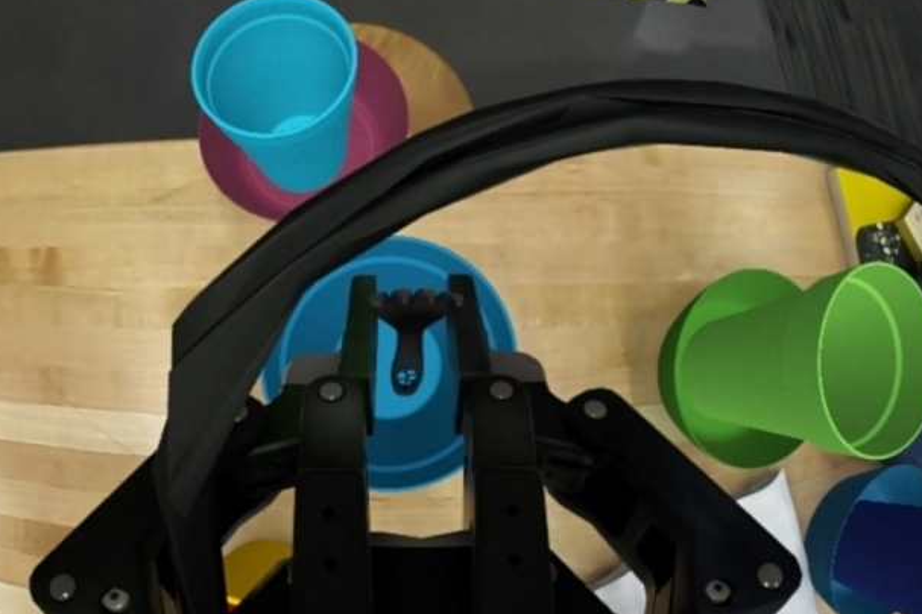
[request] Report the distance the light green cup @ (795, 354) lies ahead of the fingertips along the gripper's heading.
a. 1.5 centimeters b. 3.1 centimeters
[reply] b.
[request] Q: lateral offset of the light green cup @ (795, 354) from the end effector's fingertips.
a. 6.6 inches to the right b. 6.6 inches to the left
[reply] a.
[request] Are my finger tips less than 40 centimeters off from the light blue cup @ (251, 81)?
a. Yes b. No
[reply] a.
